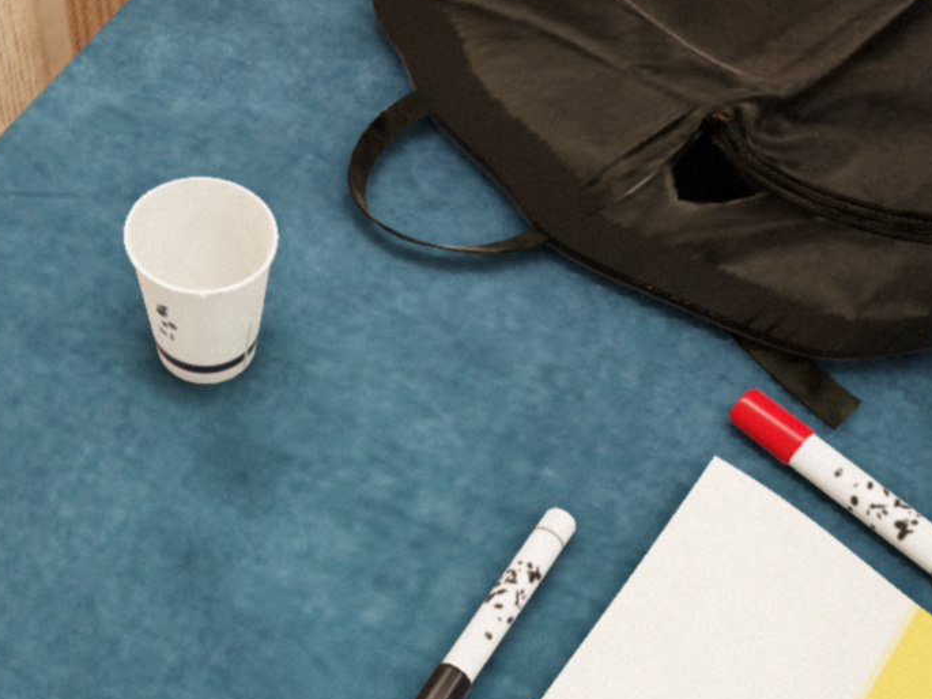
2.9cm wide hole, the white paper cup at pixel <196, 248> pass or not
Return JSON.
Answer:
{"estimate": false}
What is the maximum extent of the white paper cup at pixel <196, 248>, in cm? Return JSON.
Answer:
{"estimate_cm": 10.5}
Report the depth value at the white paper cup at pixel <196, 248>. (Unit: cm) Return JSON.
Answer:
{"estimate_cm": 74.8}
